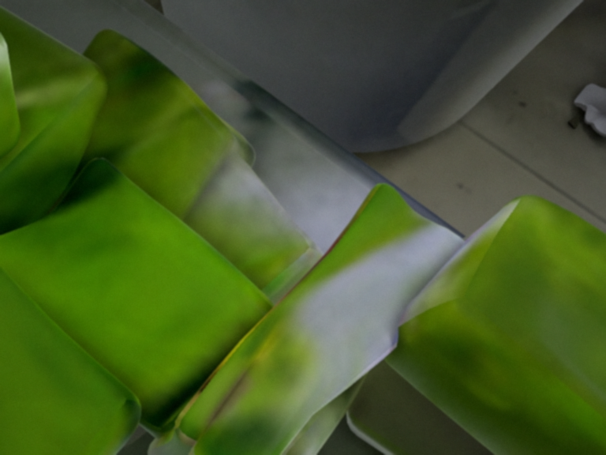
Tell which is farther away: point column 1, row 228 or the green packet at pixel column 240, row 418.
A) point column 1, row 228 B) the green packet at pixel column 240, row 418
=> A
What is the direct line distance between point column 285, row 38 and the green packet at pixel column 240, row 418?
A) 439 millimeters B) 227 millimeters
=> B
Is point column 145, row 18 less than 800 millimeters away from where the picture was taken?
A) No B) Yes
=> B
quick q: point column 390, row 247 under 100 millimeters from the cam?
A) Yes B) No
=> B
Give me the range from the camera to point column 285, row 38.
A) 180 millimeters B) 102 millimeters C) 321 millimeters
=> C
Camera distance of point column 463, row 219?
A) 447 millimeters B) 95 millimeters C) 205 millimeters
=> A
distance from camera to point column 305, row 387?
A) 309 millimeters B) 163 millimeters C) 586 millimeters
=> B
